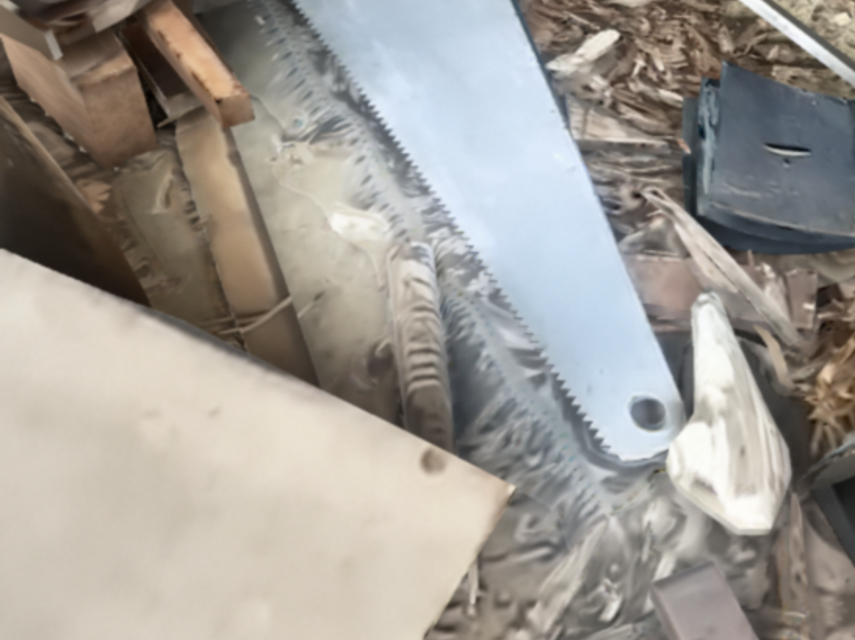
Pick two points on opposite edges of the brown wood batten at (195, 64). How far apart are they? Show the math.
Physical size ≈ 1.5 cm
Endpoints: (181, 76), (212, 50)
Apparent size = √((212 − 181)² + (76 − 50)²) = 40 px
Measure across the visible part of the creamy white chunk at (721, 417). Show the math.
Physical size ≈ 3.1 cm
Endpoints: (675, 438), (762, 399)
Apparent size = √((762 − 675)² + (438 − 399)²) = 95 px
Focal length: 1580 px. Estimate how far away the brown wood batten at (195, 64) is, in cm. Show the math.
Distance = focal length × physical size / apparent size = 1580 × 1.5 / 40 = 59.2 cm
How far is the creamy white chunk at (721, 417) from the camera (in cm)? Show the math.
Distance = focal length × physical size / apparent size = 1580 × 3.1 / 95 = 51.6 cm
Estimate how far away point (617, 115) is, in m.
0.613
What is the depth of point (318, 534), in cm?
43.3
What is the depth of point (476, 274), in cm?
56.2
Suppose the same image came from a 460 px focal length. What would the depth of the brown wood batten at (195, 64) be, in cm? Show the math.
Distance = focal length × physical size / apparent size = 460 × 1.5 / 40 = 17.2 cm
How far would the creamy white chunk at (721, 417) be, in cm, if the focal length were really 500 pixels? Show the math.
Distance = focal length × physical size / apparent size = 500 × 3.1 / 95 = 16.3 cm
